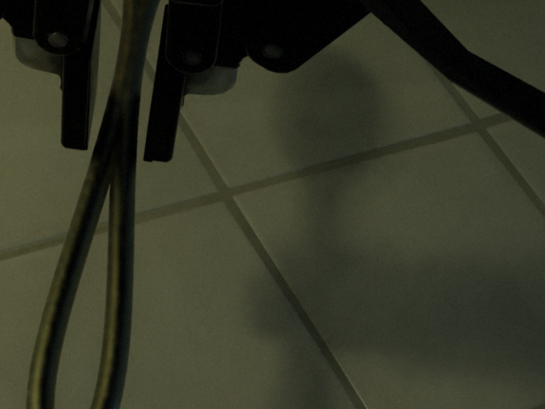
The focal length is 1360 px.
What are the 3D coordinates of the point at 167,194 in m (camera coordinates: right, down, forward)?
(-0.035, -0.003, 0.453)

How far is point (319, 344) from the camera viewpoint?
0.432 m

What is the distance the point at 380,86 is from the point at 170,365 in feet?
0.511

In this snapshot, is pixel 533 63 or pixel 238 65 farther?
pixel 533 63

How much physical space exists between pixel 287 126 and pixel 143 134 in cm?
5.4

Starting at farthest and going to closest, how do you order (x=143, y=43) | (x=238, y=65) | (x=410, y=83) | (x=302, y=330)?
1. (x=410, y=83)
2. (x=302, y=330)
3. (x=143, y=43)
4. (x=238, y=65)

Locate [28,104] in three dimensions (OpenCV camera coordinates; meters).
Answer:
(-0.083, -0.034, 0.461)

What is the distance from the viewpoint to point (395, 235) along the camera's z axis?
468 mm

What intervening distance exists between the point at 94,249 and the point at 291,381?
0.076m

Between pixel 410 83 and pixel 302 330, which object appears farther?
pixel 410 83

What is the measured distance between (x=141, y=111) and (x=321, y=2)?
7.32 inches

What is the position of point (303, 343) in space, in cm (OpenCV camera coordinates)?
(1.0, 4.4, 43.0)

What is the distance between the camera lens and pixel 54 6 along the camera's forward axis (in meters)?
0.301

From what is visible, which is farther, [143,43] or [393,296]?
[393,296]

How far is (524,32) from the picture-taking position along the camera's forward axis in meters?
0.556

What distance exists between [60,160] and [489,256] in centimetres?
15.1

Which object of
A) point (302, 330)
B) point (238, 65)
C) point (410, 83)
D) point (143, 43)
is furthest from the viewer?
point (410, 83)

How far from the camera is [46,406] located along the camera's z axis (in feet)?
0.964

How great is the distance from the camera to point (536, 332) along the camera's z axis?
458 mm

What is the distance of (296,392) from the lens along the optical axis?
417 mm

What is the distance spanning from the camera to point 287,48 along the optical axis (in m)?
0.308

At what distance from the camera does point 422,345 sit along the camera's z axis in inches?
17.39
